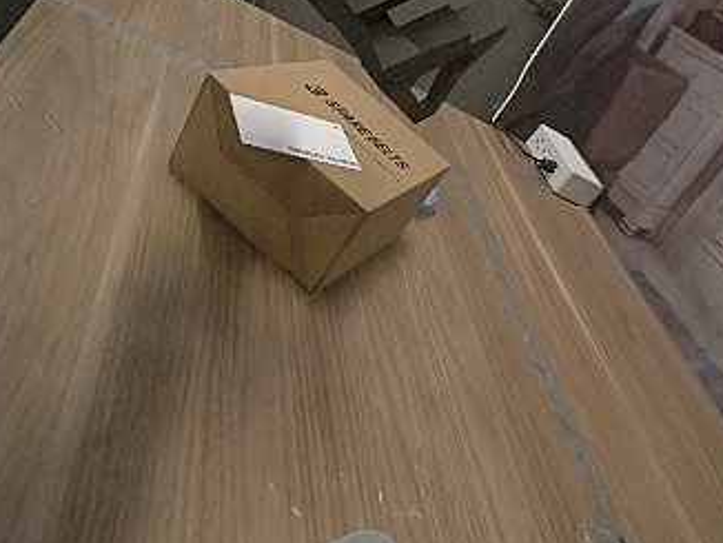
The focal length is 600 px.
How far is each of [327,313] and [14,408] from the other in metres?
0.20

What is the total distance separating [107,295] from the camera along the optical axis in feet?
1.19

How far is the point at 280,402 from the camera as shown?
0.37 meters

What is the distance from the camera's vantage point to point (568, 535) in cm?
41.0

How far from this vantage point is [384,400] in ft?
1.35

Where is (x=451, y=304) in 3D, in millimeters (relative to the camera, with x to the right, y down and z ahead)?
(82, 26, 529)

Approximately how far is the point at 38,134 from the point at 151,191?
0.08m

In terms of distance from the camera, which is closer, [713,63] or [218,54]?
[218,54]

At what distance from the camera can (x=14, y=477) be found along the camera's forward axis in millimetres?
281

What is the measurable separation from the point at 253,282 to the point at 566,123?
2.522 feet

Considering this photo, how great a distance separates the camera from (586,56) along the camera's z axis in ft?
3.21

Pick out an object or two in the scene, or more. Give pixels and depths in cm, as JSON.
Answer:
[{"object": "white power outlet box", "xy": [571, 176], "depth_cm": 84.3}, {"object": "cardboard box", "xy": [280, 196], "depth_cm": 42.4}, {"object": "white card", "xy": [265, 127], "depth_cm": 39.9}]

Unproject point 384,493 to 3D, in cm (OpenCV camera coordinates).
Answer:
(1.7, 12.3, 36.3)

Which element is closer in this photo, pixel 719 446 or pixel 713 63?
pixel 719 446

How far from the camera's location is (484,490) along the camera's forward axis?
40.1 centimetres

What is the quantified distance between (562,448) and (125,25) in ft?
1.78

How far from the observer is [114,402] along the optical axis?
12.73 inches
